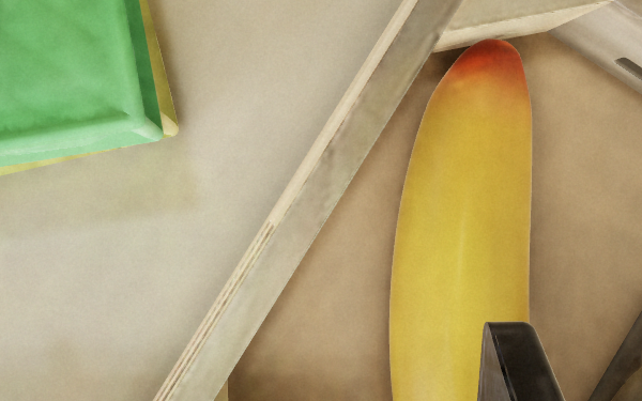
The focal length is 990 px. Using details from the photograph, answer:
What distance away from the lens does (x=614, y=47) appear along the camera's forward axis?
0.847 ft

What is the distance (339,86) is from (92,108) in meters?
0.120

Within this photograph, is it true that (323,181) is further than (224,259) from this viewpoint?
No

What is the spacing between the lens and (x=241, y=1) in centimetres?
27.5

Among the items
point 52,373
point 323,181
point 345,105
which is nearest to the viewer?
point 323,181

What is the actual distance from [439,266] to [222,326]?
0.187ft

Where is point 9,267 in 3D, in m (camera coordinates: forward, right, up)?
(0.271, -0.086, -0.019)

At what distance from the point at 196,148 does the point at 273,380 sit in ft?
0.223

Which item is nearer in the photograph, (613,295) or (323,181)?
(323,181)

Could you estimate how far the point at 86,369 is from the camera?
27.4cm

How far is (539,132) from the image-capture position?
0.278m

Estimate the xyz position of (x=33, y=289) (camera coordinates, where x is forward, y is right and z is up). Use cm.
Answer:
(27.2, -7.9, -2.5)

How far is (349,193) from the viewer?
274 mm

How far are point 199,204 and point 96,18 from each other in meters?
0.112

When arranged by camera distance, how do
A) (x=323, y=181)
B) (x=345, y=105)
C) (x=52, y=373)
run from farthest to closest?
(x=52, y=373)
(x=345, y=105)
(x=323, y=181)

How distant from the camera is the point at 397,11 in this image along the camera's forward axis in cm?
27.3

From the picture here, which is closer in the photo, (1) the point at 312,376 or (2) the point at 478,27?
(2) the point at 478,27

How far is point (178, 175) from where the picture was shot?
275mm

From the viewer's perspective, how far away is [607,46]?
26.1 cm

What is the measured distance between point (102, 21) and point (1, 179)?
0.116 meters

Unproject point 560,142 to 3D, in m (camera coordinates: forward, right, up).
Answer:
(0.279, 0.067, 0.016)

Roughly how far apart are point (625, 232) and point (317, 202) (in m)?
0.105

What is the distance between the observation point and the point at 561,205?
28.0 centimetres
